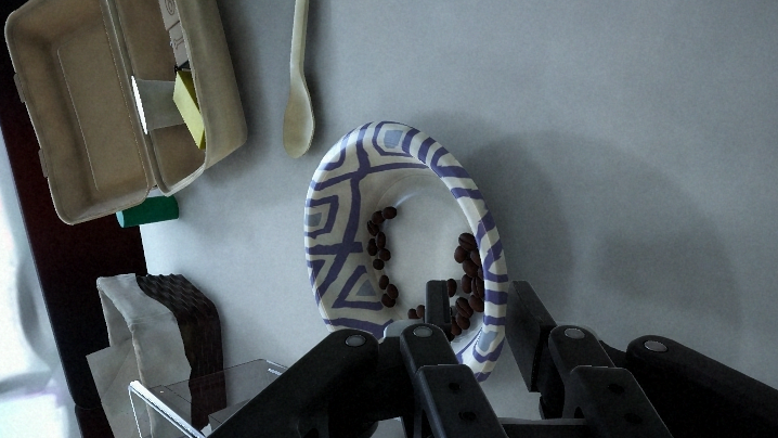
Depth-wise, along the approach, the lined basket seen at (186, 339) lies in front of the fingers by 29.4 centimeters.
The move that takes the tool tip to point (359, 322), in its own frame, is 5.0 centimeters left, 6.5 centimeters down and 10.9 centimeters forward.
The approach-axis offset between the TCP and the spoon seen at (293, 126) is 19.2 centimeters.
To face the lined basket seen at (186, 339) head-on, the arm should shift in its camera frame down.
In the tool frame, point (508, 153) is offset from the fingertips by 2.6 centimeters right, 4.5 centimeters up and 6.7 centimeters forward.
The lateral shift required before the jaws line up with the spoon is 9.9 centimeters left.
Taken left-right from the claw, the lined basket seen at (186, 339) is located 25.3 centimeters left.
